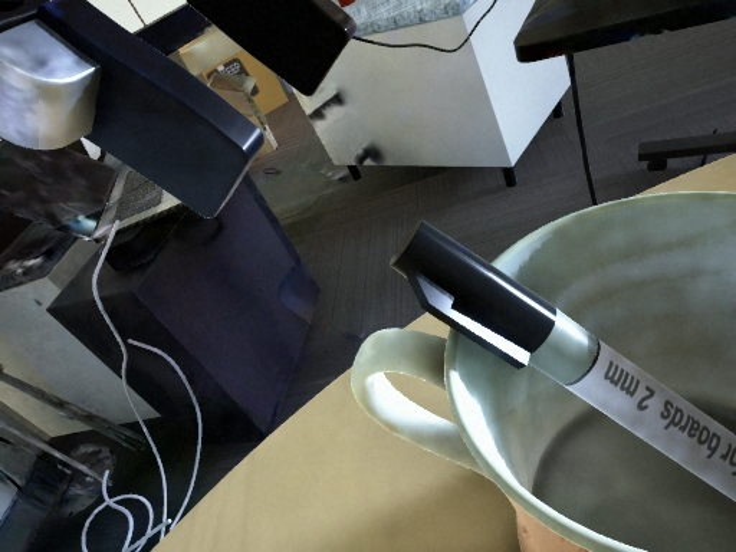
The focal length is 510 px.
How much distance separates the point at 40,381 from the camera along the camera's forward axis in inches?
51.18

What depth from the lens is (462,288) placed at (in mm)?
114

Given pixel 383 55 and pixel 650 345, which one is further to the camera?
pixel 383 55

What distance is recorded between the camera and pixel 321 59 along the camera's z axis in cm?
12.1

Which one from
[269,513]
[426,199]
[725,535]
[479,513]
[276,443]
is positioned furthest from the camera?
[426,199]

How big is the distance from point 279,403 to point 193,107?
1243 millimetres

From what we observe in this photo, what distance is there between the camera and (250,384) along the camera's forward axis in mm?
1170

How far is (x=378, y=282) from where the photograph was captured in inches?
58.84

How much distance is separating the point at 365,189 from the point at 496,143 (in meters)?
0.613

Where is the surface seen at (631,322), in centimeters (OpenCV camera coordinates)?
(8.0, 1.4, 15.5)

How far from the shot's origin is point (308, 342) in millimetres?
1421

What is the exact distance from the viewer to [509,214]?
4.874ft

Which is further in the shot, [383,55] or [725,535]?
[383,55]

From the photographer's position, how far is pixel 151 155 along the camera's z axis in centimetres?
9.1

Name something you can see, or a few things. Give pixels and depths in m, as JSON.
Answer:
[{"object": "marker", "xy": [677, 417], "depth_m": 0.121}]

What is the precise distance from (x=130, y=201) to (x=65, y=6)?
1098 millimetres

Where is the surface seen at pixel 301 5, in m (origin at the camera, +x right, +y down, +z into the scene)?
(-0.015, -0.060, 0.114)

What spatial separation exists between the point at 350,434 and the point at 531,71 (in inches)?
60.55
